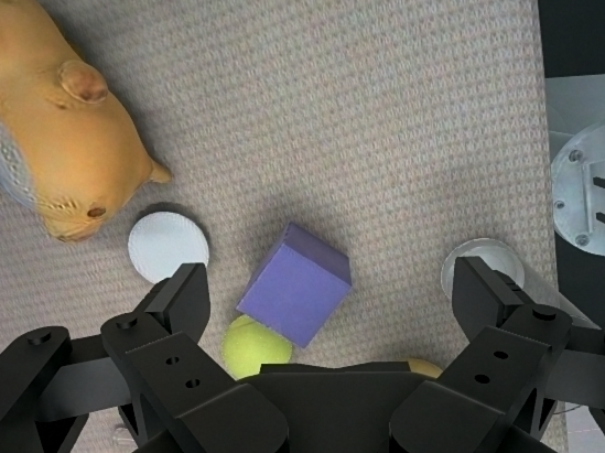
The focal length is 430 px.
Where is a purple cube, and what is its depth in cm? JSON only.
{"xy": [301, 271], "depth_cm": 34.5}
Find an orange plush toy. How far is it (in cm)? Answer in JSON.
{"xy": [9, 84], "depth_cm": 29.7}
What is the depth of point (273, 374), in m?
0.09
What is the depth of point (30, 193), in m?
0.31
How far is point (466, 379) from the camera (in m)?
0.07
